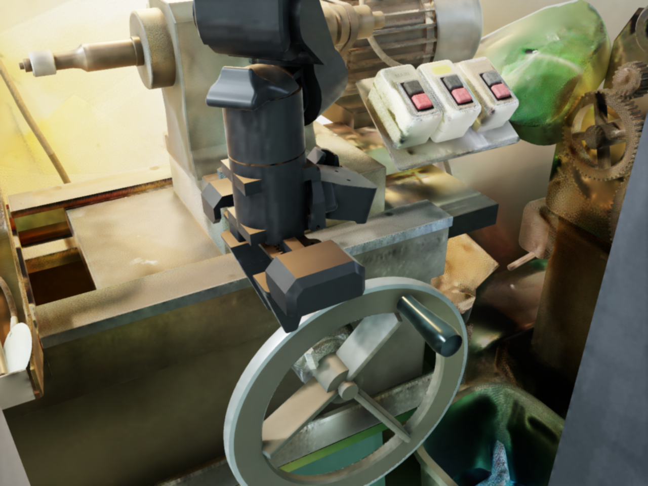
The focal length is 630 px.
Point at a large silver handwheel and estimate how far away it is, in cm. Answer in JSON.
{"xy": [441, 316], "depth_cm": 63.6}
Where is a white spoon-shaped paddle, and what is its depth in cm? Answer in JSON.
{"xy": [19, 331], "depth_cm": 48.3}
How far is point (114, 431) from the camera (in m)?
0.63
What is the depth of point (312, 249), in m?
0.45
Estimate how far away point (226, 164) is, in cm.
46.8
